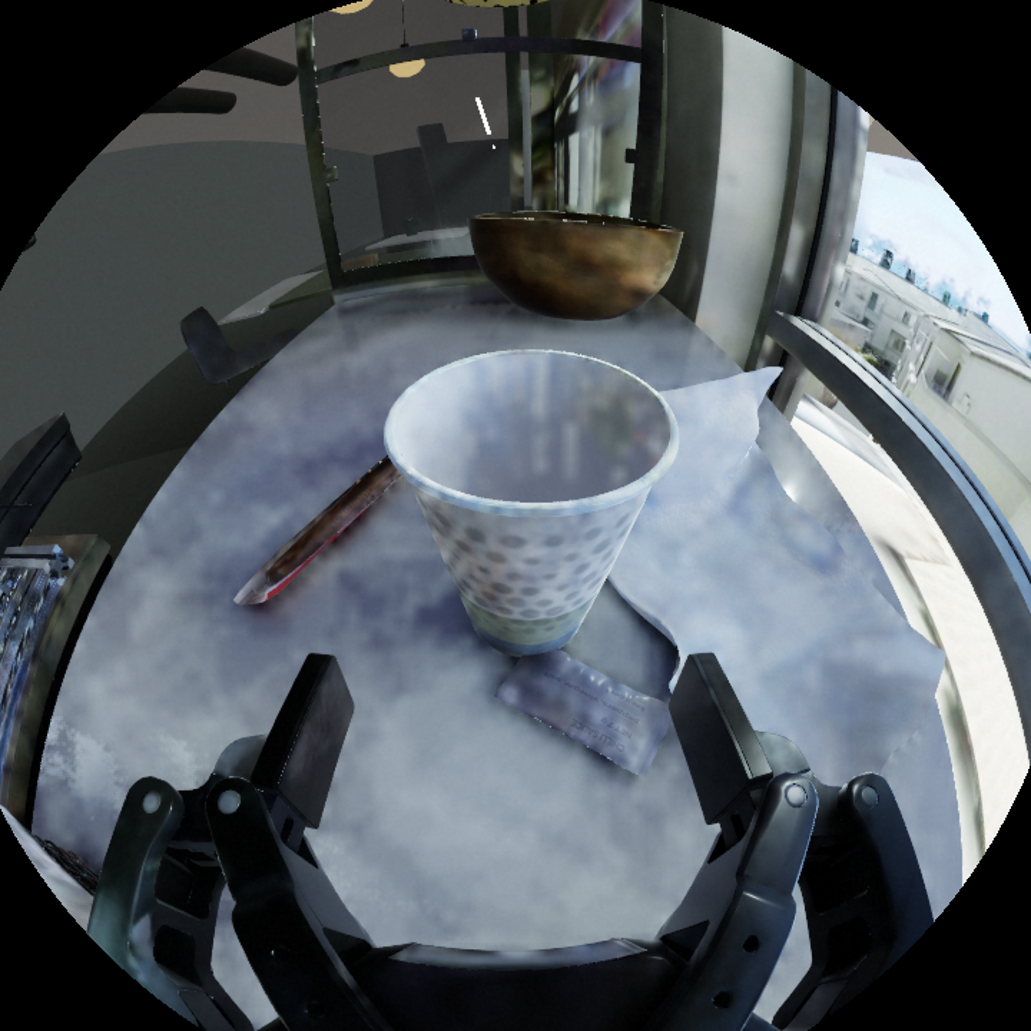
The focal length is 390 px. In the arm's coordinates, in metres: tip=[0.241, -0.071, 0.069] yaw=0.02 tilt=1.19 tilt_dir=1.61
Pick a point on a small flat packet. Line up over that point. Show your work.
Small flat packet: pixel (566, 695)
Going straight down, the gripper lands at: (515, 719)
Offset right in the image ≈ 0.022 m
Offset up in the image ≈ 0.009 m
Image right, in the arm's axes = (cos(yaw), sin(yaw)) = (cos(0.02), sin(0.02)) = (1.000, 0.020)
Image up, in the arm's axes = (-sin(yaw), cos(yaw)) = (-0.020, 1.000)
Move = offset right × image right + offset up × image up = 0.022 × (1.000, 0.020) + 0.009 × (-0.020, 1.000) = (0.022, 0.009) m
New position = tip + move = (0.241, -0.071) + (0.022, 0.009) = (0.263, -0.062) m
Length of the move = √(0.022² + 0.009²) = 0.024 m
Lined up to begin with (within 0.02 m)? 0.024 ≥ 0.02, so no
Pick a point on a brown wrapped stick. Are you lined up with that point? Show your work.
Brown wrapped stick: pixel (318, 527)
Going straight down, the gripper lands at: (515, 719)
Offset right in the image ≈ -0.120 m
Offset up in the image ≈ 0.105 m
Image right, in the arm's axes = (cos(yaw), sin(yaw)) = (cos(0.02), sin(0.02)) = (1.000, 0.020)
Image up, in the arm's axes = (-sin(yaw), cos(yaw)) = (-0.020, 1.000)
Move = offset right × image right + offset up × image up = -0.120 × (1.000, 0.020) + 0.105 × (-0.020, 1.000) = (-0.122, 0.103) m
New position = tip + move = (0.241, -0.071) + (-0.122, 0.103) = (0.119, 0.032) m
Length of the move = √((-0.122)² + 0.103²) = 0.160 m
Lined up (within 0.02 m)? 0.160 ≥ 0.02, so no
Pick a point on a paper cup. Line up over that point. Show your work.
Paper cup: pixel (501, 440)
Going straight down, the gripper lands at: (515, 719)
Offset right in the image ≈ -0.004 m
Offset up in the image ≈ 0.096 m
Image right, in the arm's axes = (cos(yaw), sin(yaw)) = (cos(0.02), sin(0.02)) = (1.000, 0.020)
Image up, in the arm's axes = (-sin(yaw), cos(yaw)) = (-0.020, 1.000)
Move = offset right × image right + offset up × image up = -0.004 × (1.000, 0.020) + 0.096 × (-0.020, 1.000) = (-0.006, 0.096) m
New position = tip + move = (0.241, -0.071) + (-0.006, 0.096) = (0.235, 0.025) m
Length of the move = √((-0.006)² + 0.096²) = 0.096 m
Lined up to begin with (within 0.02 m)? 0.096 ≥ 0.02, so no
